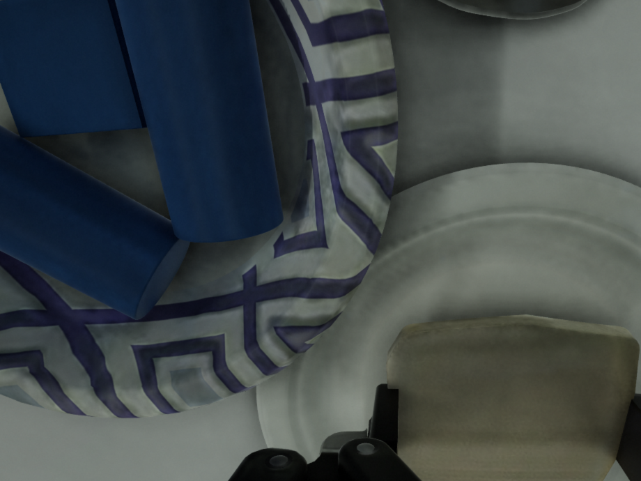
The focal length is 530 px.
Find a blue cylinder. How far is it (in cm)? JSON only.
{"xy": [132, 260], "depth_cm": 13.2}
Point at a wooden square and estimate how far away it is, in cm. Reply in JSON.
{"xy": [568, 383], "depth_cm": 15.2}
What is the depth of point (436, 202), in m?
0.14
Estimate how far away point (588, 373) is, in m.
0.15
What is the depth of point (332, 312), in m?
0.13
